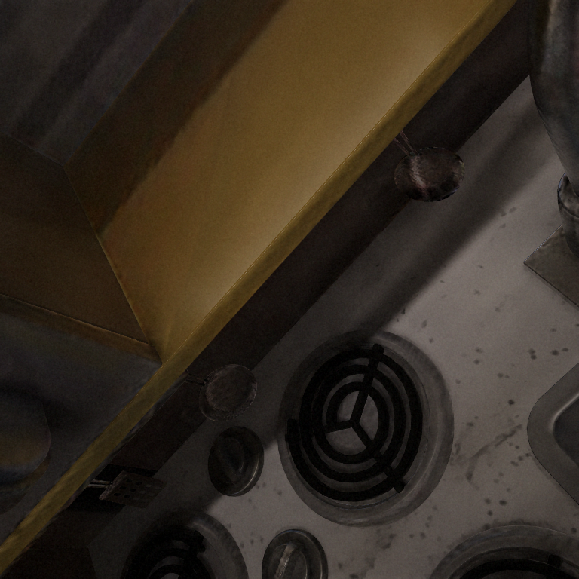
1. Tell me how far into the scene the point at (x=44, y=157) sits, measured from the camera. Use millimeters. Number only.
260
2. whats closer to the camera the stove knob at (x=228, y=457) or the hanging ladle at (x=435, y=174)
hanging ladle
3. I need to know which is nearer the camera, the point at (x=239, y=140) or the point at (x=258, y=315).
point at (x=239, y=140)
